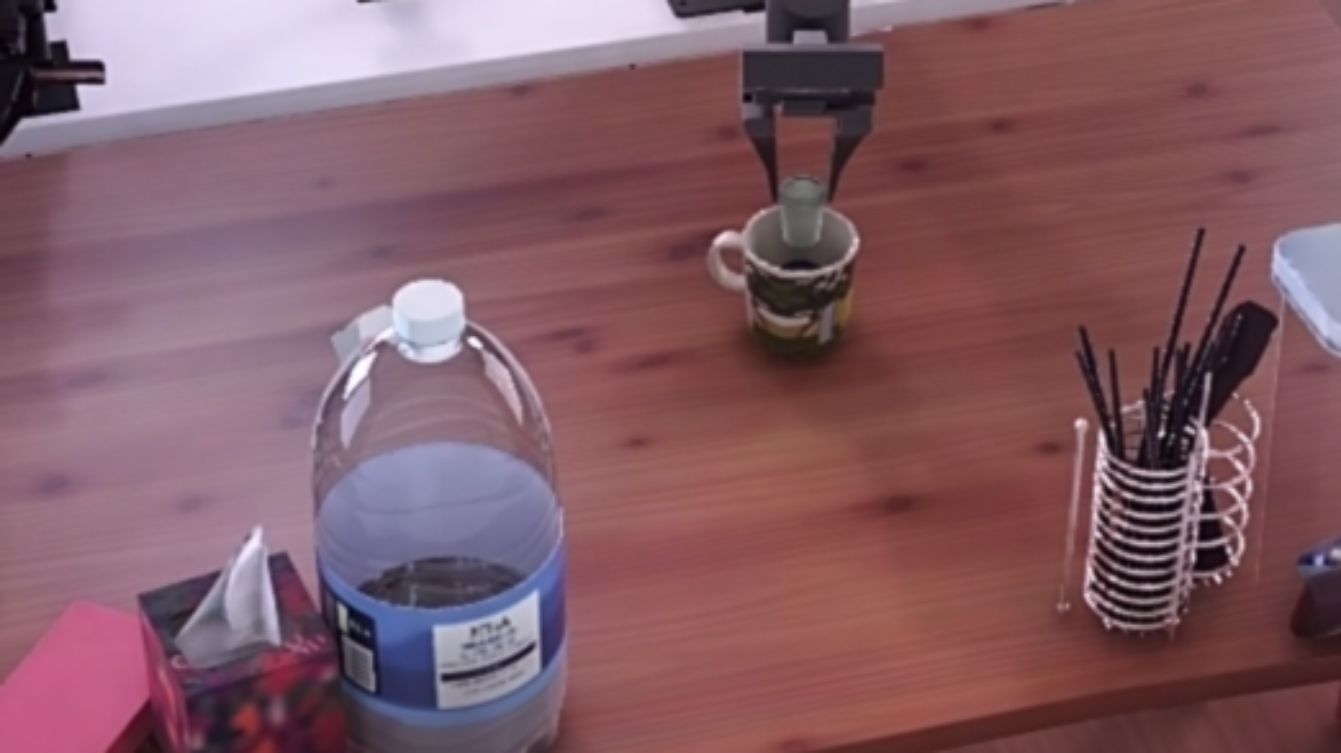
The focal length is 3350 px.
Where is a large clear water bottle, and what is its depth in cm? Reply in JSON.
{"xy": [473, 690], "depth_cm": 194.0}
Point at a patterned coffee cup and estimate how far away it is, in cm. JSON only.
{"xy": [820, 312], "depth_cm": 231.3}
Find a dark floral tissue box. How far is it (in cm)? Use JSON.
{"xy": [268, 726], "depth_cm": 193.8}
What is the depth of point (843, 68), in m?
2.134
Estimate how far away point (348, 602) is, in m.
1.918
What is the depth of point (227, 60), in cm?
258.8
